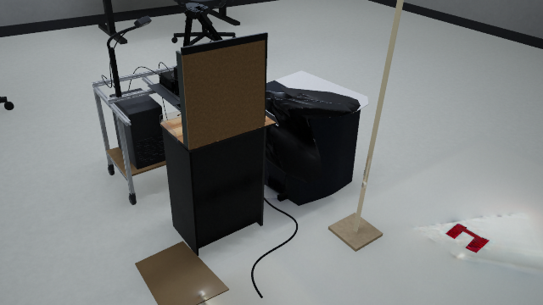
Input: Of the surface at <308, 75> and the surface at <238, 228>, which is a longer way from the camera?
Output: the surface at <308, 75>
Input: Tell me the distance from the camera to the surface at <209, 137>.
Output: approximately 5 feet
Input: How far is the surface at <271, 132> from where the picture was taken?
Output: approximately 7 feet
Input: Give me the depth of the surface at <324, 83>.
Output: approximately 7 feet
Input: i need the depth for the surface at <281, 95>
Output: approximately 6 feet
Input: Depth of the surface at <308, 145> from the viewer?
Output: approximately 6 feet
